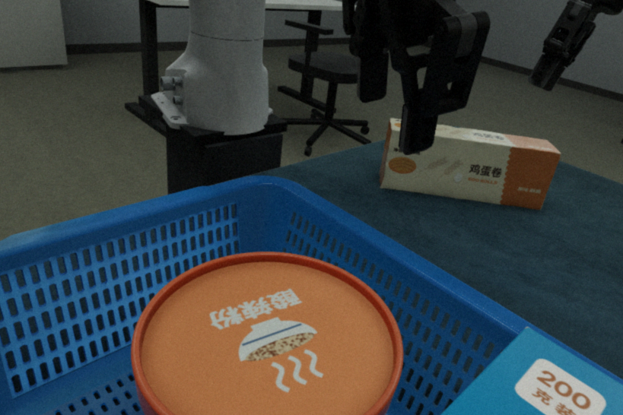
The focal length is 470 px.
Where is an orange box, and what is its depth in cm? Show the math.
Position in the image: (512, 169)
Edges: (383, 152), (553, 176)
Size in pixels = sqrt((553 - 383)^2 + (176 - 152)^2) = 172 px
True size ≈ 23.2 cm
Distance = focal length * true size / size in pixels = 470 * 23.2 / 172 = 63.4 cm
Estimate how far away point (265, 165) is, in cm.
79.1
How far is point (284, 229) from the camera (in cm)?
38.7
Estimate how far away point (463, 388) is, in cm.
28.9
